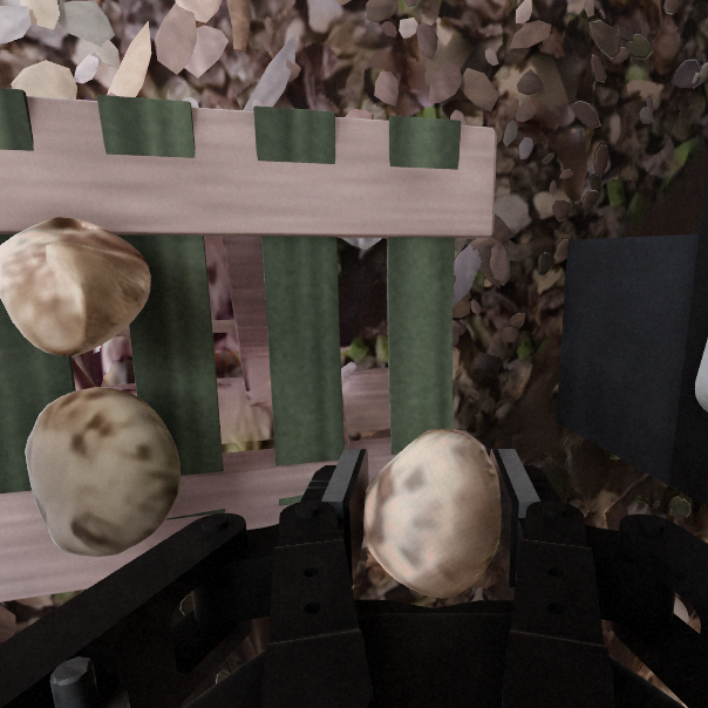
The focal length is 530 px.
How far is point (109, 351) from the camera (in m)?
0.325
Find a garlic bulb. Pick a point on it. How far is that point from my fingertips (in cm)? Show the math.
Where the fingertips would meet: pixel (429, 487), depth ~ 15.4 cm
Garlic bulb: pixel (431, 544), depth ~ 12.7 cm
Ahead = object depth - fingertip depth = 12.7 - 15.4 = -2.7 cm
Right of the fingertips ~ 0.0 cm
Down from the fingertips ~ 0.8 cm
Straight-line distance = sqrt(ahead**2 + right**2 + down**2) = sqrt((-2.7)**2 + 0.0**2 + 0.8**2) = 2.8 cm
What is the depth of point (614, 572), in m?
0.106
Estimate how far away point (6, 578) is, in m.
0.192
